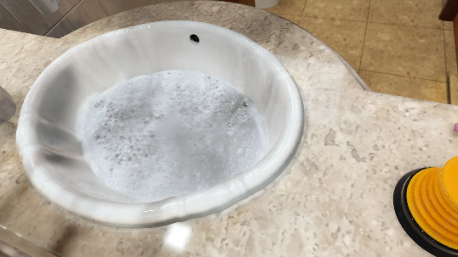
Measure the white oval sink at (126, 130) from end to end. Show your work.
True size: about 41.9 cm
Edges: (19, 155), (299, 91)
Size in the image = sqrt((299 - 19)^2 + (155 - 91)^2) = 287 px
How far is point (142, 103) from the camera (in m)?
0.559
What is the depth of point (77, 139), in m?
0.519
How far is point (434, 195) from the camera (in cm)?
26.5
